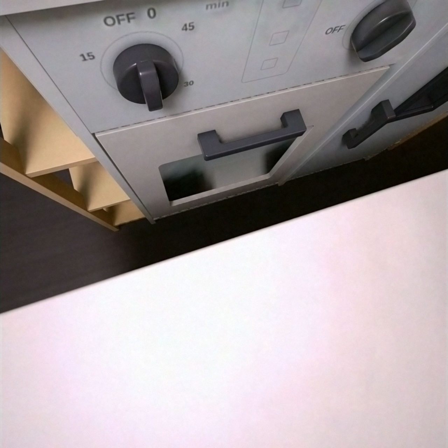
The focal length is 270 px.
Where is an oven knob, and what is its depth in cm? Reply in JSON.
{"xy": [387, 31], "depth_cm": 19.6}
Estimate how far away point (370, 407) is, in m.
0.204
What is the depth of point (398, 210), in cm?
23.6
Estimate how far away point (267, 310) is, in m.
0.207
